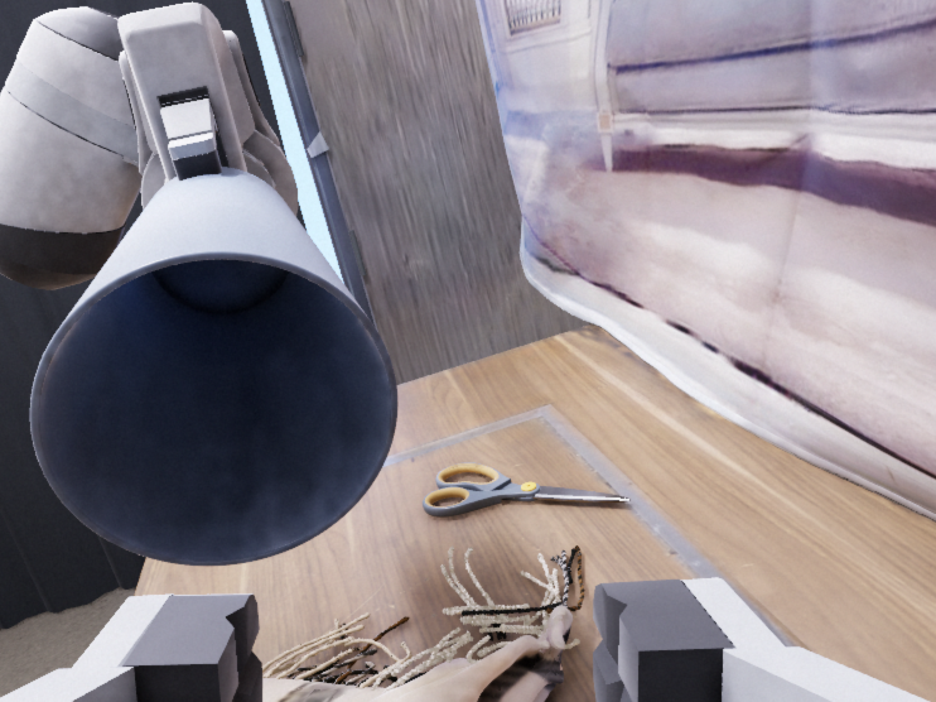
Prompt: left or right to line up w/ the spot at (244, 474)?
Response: left

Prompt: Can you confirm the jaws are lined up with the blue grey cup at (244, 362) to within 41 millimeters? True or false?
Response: false

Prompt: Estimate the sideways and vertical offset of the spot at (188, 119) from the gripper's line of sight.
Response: 96 millimeters to the left / 99 millimeters up

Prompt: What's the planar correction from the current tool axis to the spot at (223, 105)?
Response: 87 millimeters to the left / 109 millimeters up

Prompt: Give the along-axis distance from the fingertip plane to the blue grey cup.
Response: 206 millimeters

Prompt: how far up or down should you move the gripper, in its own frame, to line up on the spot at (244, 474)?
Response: 25 millimeters down

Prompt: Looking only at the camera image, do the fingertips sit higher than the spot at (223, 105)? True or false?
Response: false

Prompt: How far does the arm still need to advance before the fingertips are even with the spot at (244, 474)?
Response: 136 millimeters

